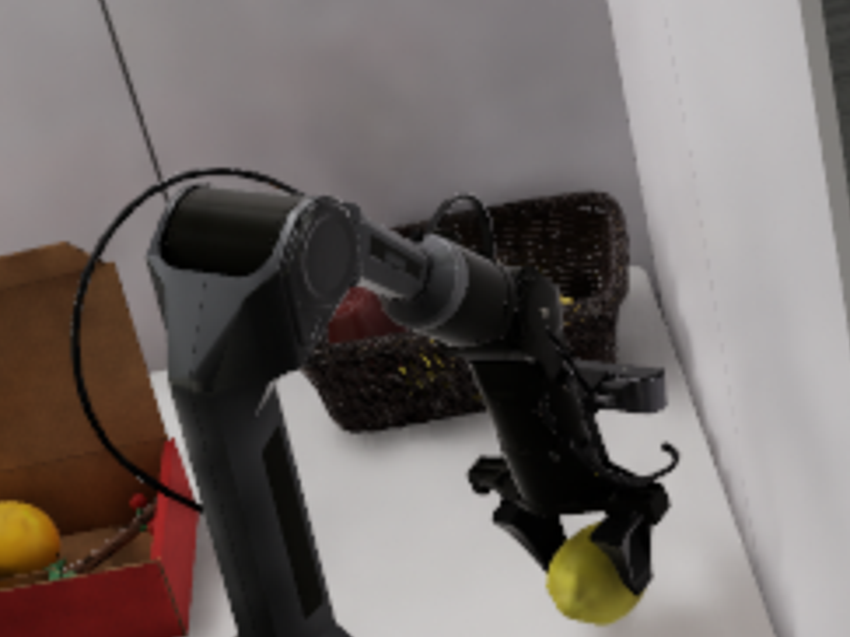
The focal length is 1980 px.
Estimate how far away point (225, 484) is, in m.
1.041
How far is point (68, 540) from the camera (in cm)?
164.9
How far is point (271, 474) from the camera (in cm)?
104.8
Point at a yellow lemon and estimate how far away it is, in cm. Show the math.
Pixel: (589, 586)
Edge pixels: (563, 546), (617, 619)
Size in the image = √((617 − 563)² + (619 − 546)²) = 91 px
Physical size ≈ 5.9 cm
Distance from the camera = focal length × physical size ÷ size in the image = 1980 × 5.9 ÷ 91 = 128.4 cm
